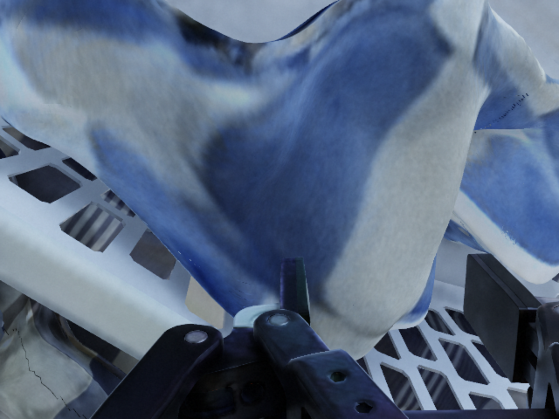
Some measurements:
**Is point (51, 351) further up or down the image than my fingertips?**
In the image, point (51, 351) appears further down.

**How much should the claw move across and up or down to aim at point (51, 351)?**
I'd say 184 millimeters to the left and 120 millimeters down.

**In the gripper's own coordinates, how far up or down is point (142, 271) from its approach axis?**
The TCP, moving up or down in the end effector's frame to center on point (142, 271), needs to go 30 millimeters down.

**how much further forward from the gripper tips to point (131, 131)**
Roughly 82 millimeters ahead of the tips.

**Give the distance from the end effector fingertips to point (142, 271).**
It measures 130 millimeters.

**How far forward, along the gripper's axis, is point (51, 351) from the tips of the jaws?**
Looks like 153 millimeters.

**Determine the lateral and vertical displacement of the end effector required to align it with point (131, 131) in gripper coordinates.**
The alignment correction needed for point (131, 131) in the end effector's frame is 99 millimeters to the left and 36 millimeters up.

